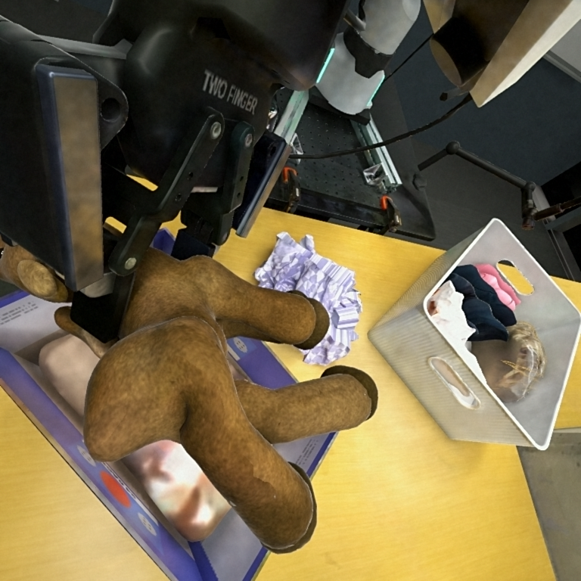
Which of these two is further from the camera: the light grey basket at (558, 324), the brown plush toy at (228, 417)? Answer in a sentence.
I think the light grey basket.
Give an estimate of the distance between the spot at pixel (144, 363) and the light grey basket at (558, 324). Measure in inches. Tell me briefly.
roughly 34.8 in
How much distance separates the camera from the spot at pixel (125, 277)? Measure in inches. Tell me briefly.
Depth: 4.7 in.
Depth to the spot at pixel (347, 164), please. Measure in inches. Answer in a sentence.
It's about 30.9 in away.
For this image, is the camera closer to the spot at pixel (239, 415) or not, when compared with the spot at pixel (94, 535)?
Yep.
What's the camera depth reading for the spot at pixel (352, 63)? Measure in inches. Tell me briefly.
Approximately 27.1 in.
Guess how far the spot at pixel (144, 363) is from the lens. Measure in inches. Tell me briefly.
Around 4.0 in.
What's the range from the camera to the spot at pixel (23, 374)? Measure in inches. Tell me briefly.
Estimated at 10.1 in.
